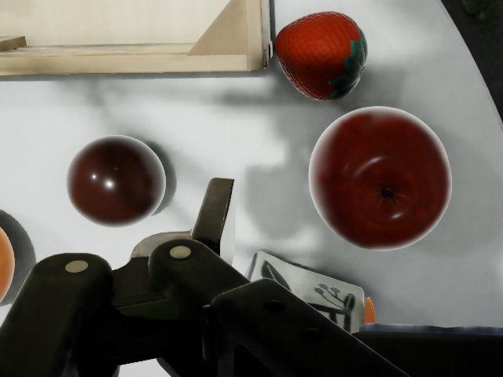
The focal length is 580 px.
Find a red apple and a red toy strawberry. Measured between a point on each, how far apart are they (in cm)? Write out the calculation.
Red apple: pixel (405, 170), depth ≈ 27.3 cm
Red toy strawberry: pixel (317, 64), depth ≈ 28.7 cm
Offset across the image ≈ 6.7 cm
Depth offset = 28.7 − 27.3 = 1.4 cm
Distance = √(offset across the image² + depth offset²) = √(6.7² + 1.4²) = 6.8 cm
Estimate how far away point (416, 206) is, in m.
0.28
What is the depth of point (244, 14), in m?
0.27
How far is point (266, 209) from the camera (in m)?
0.36
